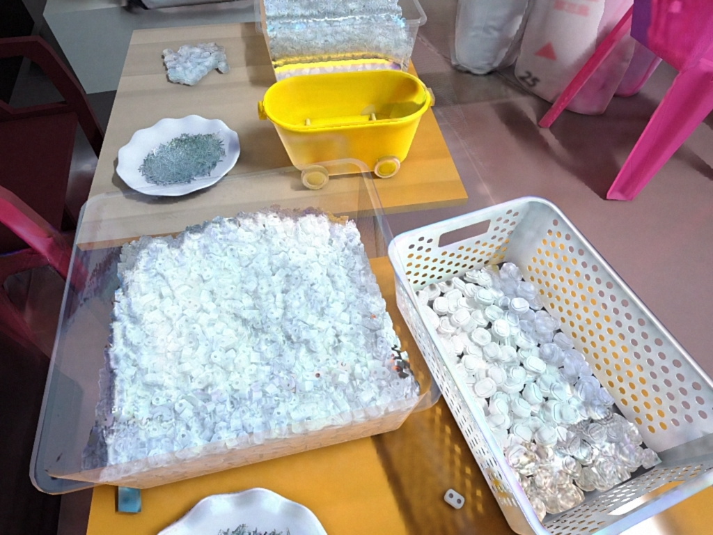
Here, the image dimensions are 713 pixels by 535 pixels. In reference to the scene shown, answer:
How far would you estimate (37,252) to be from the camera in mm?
731

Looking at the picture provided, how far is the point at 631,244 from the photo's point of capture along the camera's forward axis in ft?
4.078

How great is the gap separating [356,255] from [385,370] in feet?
0.519

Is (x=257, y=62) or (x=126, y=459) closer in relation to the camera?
(x=126, y=459)

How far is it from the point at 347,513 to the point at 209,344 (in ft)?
0.684

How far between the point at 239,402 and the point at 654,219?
1.397 metres

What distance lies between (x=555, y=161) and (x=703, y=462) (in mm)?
1262

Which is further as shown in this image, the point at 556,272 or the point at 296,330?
the point at 556,272

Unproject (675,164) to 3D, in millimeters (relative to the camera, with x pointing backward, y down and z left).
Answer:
(-1447, -350, -1080)

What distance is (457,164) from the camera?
1436mm

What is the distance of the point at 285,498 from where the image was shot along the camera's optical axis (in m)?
0.394

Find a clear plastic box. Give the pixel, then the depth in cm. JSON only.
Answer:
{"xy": [339, 196], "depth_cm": 52.2}

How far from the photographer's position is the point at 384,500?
0.413 meters

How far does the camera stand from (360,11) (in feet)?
2.744

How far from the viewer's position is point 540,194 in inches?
53.49

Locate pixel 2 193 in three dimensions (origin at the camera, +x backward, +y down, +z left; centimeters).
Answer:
(-62.9, -10.9, 52.1)

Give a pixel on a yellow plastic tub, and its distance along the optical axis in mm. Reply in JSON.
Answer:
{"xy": [317, 103], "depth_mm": 695}

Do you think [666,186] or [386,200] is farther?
[666,186]

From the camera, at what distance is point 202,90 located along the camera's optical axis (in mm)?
802
